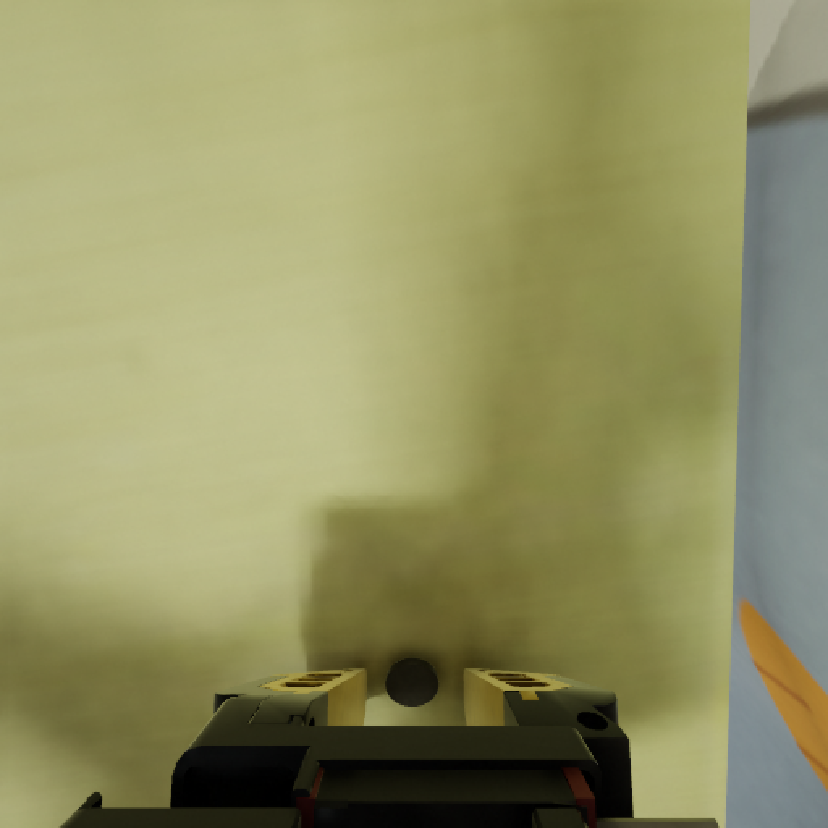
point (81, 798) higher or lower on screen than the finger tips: Lower.
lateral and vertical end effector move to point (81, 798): Left 13.4 cm, then down 5.2 cm.
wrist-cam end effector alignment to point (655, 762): Right 9.4 cm, then down 3.5 cm.
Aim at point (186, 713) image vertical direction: Down.
